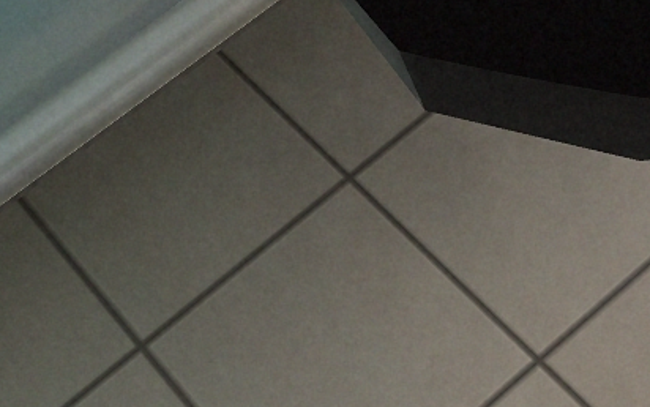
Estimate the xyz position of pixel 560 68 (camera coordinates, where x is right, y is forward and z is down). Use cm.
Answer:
(0.4, 2.1, -0.2)

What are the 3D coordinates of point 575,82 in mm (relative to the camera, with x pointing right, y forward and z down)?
(5, 21, -2)

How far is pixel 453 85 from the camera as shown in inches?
0.75

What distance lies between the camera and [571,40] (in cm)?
2.2

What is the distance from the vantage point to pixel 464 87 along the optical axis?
1.9 cm

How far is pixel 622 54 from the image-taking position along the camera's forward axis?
0.02 m

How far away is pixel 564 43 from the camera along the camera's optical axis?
22 mm

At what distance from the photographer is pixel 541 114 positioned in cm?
1.9

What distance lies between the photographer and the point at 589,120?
0.75 inches

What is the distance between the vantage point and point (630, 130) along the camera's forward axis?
0.063 feet

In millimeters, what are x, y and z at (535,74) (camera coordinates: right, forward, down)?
(4, 21, -2)

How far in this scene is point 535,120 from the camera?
20 mm
